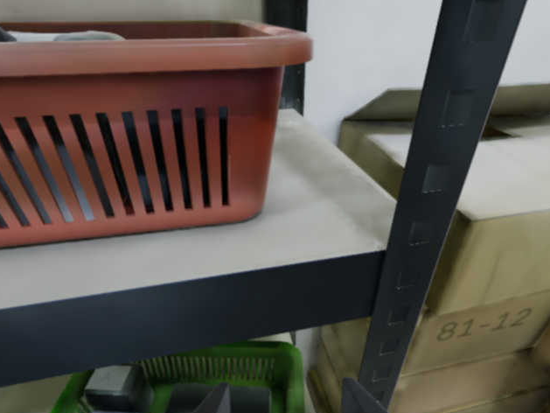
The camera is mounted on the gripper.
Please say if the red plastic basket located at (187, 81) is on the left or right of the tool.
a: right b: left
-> b
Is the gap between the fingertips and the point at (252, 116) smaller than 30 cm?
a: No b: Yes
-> b
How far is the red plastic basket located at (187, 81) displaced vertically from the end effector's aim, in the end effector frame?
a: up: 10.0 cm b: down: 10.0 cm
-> a
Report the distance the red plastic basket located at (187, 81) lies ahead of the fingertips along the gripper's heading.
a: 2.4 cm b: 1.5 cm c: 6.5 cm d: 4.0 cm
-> c
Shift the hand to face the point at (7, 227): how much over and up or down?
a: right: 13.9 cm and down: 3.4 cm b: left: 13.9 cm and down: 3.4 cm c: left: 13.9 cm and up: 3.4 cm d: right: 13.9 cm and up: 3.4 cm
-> c
